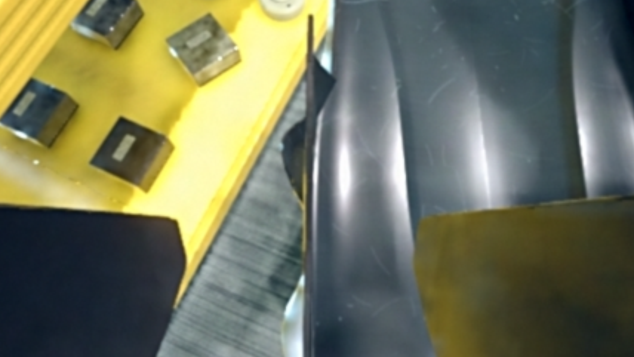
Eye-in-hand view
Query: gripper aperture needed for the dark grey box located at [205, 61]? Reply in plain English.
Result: Around 102 millimeters across.
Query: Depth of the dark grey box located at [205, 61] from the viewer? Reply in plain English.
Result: The depth is 826 millimeters.
